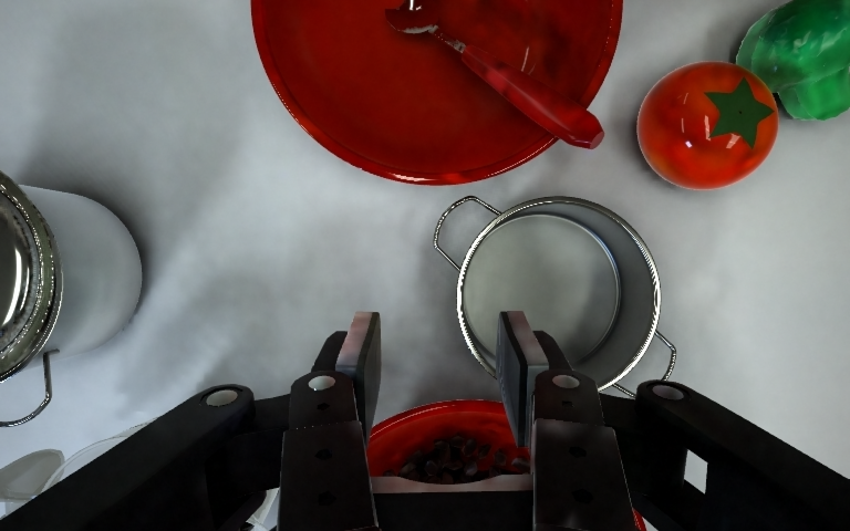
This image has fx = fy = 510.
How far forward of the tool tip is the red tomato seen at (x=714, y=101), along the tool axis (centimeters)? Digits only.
10.3
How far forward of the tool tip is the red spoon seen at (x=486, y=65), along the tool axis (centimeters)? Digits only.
11.2
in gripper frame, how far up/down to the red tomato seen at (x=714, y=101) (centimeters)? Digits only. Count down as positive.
-7.0
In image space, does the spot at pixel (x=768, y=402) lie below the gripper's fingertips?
yes
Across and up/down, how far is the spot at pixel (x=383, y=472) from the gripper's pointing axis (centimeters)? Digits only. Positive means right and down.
(-2.5, 11.6)
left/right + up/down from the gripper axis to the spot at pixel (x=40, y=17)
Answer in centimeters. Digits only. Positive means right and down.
(-21.4, -11.5)
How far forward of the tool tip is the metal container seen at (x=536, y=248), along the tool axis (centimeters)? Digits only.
13.0
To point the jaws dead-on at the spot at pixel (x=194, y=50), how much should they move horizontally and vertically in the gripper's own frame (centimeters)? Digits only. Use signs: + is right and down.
(-13.0, -9.8)
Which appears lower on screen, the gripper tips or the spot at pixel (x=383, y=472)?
the spot at pixel (x=383, y=472)
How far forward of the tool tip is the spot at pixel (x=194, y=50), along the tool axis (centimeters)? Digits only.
16.1
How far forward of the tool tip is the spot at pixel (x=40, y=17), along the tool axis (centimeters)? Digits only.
16.6
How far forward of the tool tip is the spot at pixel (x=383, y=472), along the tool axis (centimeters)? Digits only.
8.7
